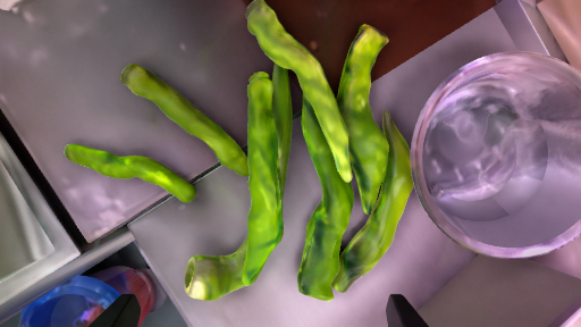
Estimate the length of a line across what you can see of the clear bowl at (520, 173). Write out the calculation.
Physical span ~ 18.6 cm
Edges: (495, 53), (495, 258)
Span in pixels = 258 - 53 = 205 px
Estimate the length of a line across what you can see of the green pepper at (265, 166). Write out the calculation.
Physical span ~ 19.6 cm
Edges: (262, 267), (268, 73)
Span in pixels = sqrt((268 - 262)**2 + (267 - 73)**2) = 194 px
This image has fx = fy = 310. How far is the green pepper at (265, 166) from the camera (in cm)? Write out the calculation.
Distance from the camera = focal length * physical span / span in pixels = 310 * 19.6 / 194 = 31.3 cm
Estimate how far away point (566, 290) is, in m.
0.240
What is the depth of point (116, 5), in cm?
34.7
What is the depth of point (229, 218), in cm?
35.7
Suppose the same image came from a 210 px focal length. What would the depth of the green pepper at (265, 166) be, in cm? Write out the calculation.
Distance from the camera = focal length * physical span / span in pixels = 210 * 19.6 / 194 = 21.2 cm
